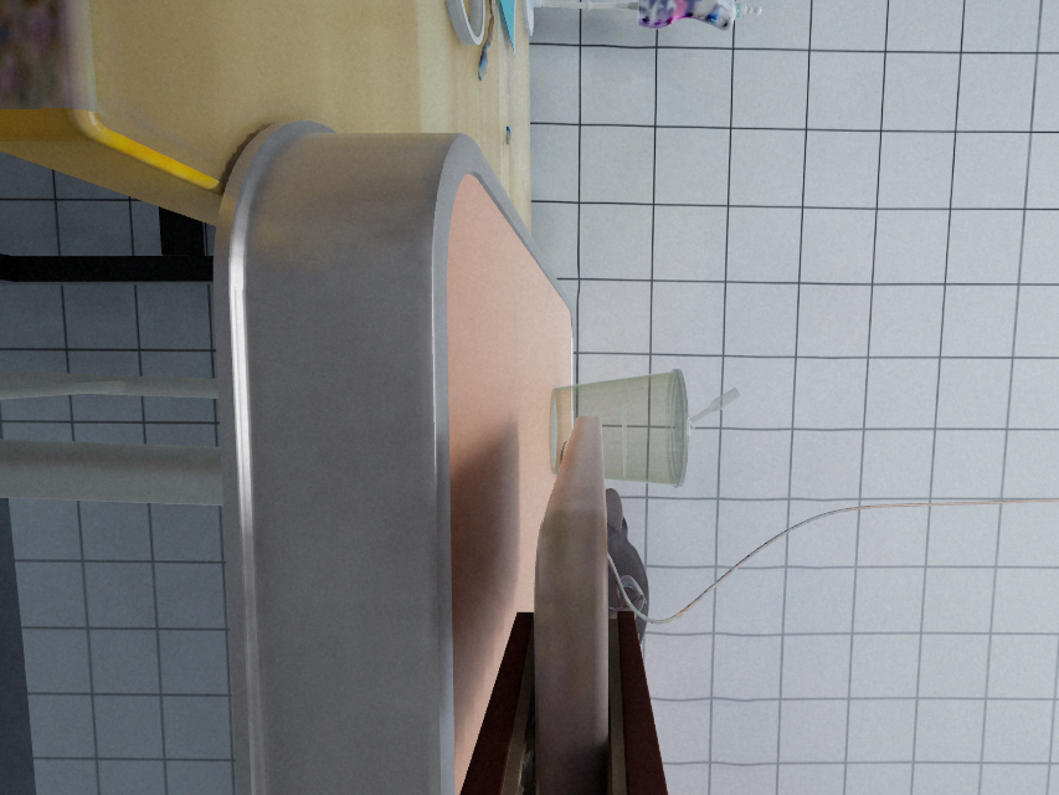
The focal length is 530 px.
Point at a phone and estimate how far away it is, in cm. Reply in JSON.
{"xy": [566, 709], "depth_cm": 8.2}
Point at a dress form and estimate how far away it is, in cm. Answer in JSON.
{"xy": [664, 15], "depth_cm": 59.8}
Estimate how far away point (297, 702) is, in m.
0.128
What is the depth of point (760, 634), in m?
0.765
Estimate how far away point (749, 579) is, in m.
0.757
